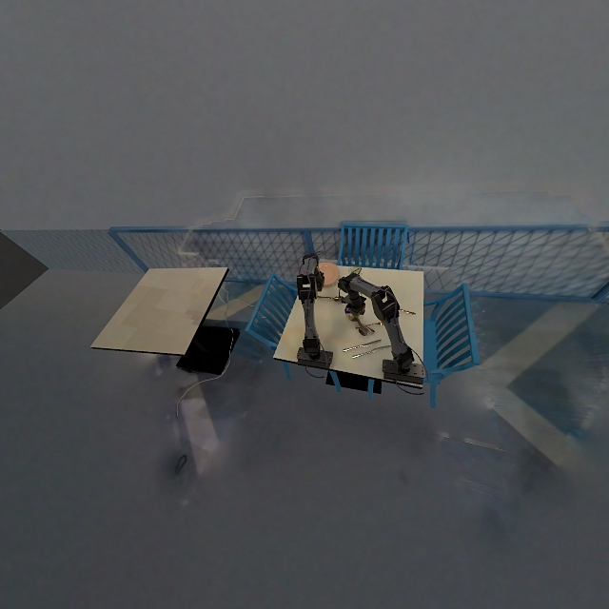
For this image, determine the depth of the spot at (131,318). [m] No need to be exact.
1.9 m
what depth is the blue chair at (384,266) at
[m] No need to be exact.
2.1 m
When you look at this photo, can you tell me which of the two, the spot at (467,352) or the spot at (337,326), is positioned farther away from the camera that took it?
the spot at (337,326)
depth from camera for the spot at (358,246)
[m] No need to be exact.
2.1 m
